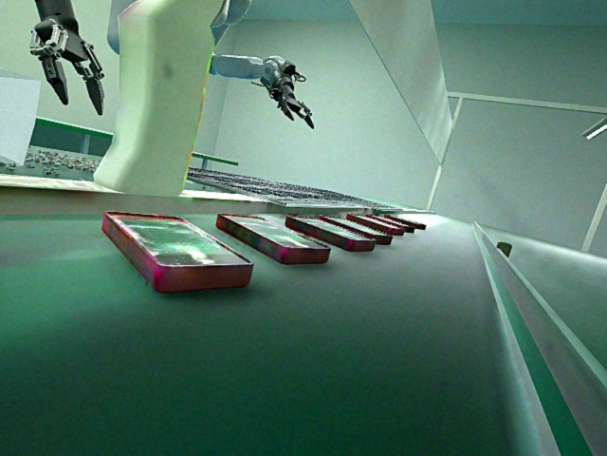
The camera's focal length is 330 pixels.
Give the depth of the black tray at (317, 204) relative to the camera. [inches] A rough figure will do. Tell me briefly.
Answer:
The camera is 26 inches from the black tray at (317, 204).
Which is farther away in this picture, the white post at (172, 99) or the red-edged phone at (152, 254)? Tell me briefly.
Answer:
The white post is further.
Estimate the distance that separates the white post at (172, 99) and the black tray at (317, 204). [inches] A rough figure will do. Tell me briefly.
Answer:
Around 15 inches.
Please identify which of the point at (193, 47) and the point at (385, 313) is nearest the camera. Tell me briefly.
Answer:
The point at (385, 313) is closer to the camera.
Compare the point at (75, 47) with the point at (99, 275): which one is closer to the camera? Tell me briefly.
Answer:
Closer: the point at (99, 275)
